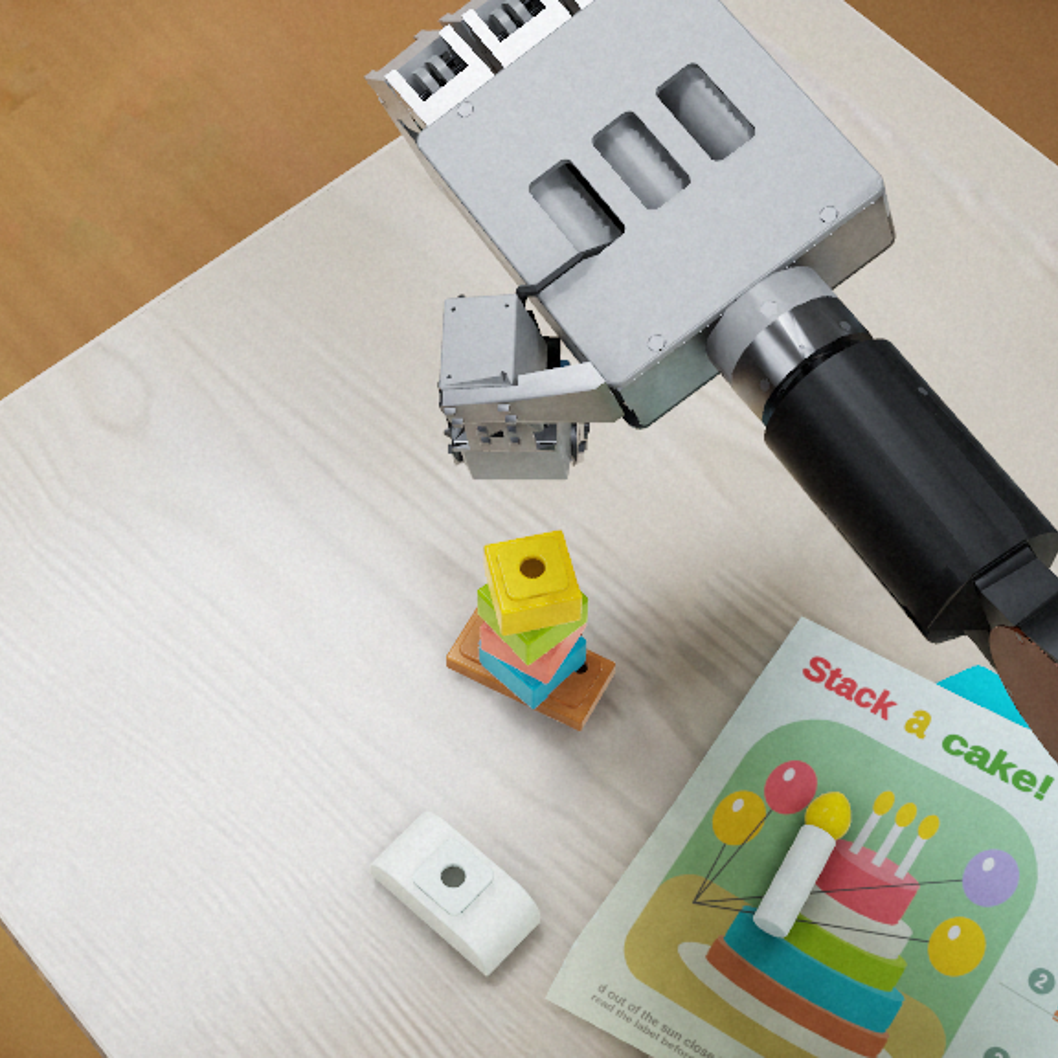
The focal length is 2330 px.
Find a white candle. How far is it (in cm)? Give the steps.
Location: (805, 847)
Opposite edges: (764, 929), (842, 793)
Span in pixels = √((842 - 764)² + (929 - 793)²) = 157 px
True span ≈ 6.3 cm
Depth = focal length × true span / span in pixels = 2330 × 6.3 / 157 = 93.5 cm
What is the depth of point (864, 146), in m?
1.11
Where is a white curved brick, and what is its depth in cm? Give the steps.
Location: (443, 899)
Opposite edges: (397, 837), (518, 944)
Span in pixels = √((518 - 397)² + (944 - 837)²) = 162 px
True span ≈ 6.3 cm
Depth = focal length × true span / span in pixels = 2330 × 6.3 / 162 = 90.6 cm
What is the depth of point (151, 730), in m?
0.98
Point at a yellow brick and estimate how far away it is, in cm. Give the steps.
Location: (520, 570)
Opposite edges: (523, 536), (542, 627)
Span in pixels = √((542 - 523)² + (627 - 536)²) = 93 px
True span ≈ 3.6 cm
Depth = focal length × true span / span in pixels = 2330 × 3.6 / 93 = 90.2 cm
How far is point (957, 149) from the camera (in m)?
1.11
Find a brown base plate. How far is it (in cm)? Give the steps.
Location: (568, 708)
Opposite edges: (557, 721), (597, 654)
Span in pixels = √((597 - 557)² + (721 - 654)²) = 78 px
True span ≈ 3.3 cm
Depth = focal length × true span / span in pixels = 2330 × 3.3 / 78 = 98.6 cm
